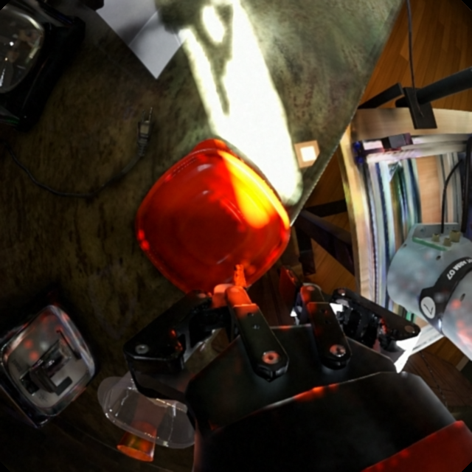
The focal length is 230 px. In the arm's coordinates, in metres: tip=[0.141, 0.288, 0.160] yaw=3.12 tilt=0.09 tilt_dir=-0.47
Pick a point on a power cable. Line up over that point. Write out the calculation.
Power cable: at (144, 130)
Going straight down, the gripper lands at: (254, 248)
Error right in the picture ≈ -0.124 m
Error up in the picture ≈ 0.129 m
Picture right, in the arm's axes = (cos(yaw), sin(yaw)) = (cos(3.12), sin(3.12)) = (-1.000, 0.022)
Picture up, in the arm's axes = (-sin(yaw), cos(yaw)) = (-0.022, -1.000)
Move = error right * picture right + error up * picture up = -0.124 * (-1.000, 0.022) + 0.129 * (-0.022, -1.000) = (0.121, -0.132) m
Goal = tip + move = (0.141, 0.288) + (0.121, -0.132) = (0.262, 0.156) m
Length of the move = sqrt(0.121^2 + (-0.132)^2) = 0.179 m
Lined up before the move (within 0.02 m)? 0.179 >= 0.02, so no
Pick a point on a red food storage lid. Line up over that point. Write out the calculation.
Red food storage lid: at (177, 214)
Going straight down, the gripper lands at: (254, 248)
Error right in the picture ≈ -0.087 m
Error up in the picture ≈ 0.034 m
Picture right, in the arm's axes = (cos(yaw), sin(yaw)) = (cos(3.12), sin(3.12)) = (-1.000, 0.022)
Picture up, in the arm's axes = (-sin(yaw), cos(yaw)) = (-0.022, -1.000)
Move = error right * picture right + error up * picture up = -0.087 * (-1.000, 0.022) + 0.034 * (-0.022, -1.000) = (0.086, -0.036) m
Goal = tip + move = (0.141, 0.288) + (0.086, -0.036) = (0.227, 0.252) m
Length of the move = sqrt(0.086^2 + (-0.036)^2) = 0.093 m
Lined up before the move (within 0.02 m)? 0.093 >= 0.02, so no
